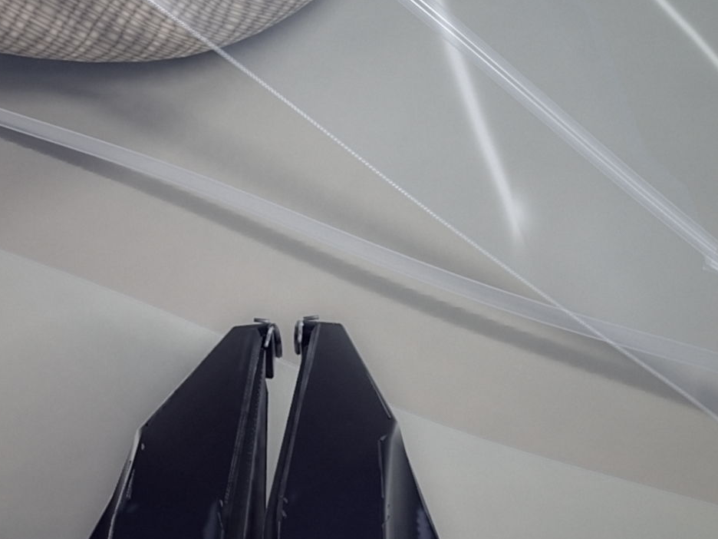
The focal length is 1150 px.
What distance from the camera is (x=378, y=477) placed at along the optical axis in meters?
0.073

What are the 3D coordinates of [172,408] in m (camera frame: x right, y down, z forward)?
(-0.013, 0.010, 0.083)

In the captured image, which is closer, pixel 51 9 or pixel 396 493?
pixel 396 493

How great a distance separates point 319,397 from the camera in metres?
0.084

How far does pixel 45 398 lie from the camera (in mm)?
125

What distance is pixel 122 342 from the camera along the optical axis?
5.02 inches

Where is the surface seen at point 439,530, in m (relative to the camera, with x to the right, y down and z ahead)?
(0.008, 0.027, 0.119)

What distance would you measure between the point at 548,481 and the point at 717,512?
0.058 feet

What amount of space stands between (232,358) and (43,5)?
0.052 meters

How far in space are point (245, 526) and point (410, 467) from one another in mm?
14

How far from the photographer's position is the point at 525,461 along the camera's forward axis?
0.122m

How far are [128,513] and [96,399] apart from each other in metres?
0.057

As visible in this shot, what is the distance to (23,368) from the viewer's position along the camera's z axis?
126 millimetres

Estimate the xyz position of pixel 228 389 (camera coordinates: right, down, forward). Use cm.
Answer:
(-1.0, 0.9, 8.5)

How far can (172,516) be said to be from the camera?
6.9cm

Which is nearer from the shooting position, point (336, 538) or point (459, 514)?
point (336, 538)

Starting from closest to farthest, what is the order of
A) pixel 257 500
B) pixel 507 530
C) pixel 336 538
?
pixel 336 538, pixel 257 500, pixel 507 530

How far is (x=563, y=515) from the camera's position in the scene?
0.392 ft

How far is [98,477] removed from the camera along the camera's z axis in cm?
12.1

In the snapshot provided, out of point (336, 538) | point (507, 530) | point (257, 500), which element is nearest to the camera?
point (336, 538)

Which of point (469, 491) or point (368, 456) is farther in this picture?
point (469, 491)

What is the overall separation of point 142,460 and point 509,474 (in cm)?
5.5
